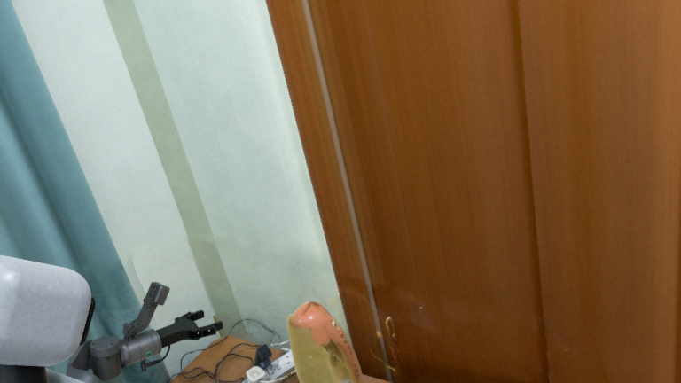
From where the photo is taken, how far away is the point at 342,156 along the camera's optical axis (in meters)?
1.345

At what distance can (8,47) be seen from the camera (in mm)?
1287

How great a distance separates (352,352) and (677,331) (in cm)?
63.8

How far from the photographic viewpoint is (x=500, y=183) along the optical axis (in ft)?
3.892

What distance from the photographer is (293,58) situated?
1.285 metres

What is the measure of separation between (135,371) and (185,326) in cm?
26.0

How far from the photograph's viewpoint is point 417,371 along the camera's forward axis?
155.5cm

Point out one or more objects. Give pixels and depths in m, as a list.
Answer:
- black adapter plug (263, 363): 1.607 m
- yellow container (325, 350): 1.443 m

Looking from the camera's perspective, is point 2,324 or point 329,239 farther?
point 329,239

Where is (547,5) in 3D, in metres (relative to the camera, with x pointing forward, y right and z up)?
(0.992, 0.313, 0.281)

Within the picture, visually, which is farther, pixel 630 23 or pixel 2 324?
pixel 630 23

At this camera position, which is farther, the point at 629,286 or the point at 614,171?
the point at 629,286

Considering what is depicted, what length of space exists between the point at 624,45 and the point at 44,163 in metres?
1.144

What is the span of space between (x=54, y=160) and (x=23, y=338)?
751mm

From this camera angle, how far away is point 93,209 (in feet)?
4.805

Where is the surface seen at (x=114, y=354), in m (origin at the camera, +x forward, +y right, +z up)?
(1.369, -0.472, -0.340)

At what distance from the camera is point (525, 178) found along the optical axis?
1.155m

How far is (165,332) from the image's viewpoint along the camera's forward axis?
1.475 metres
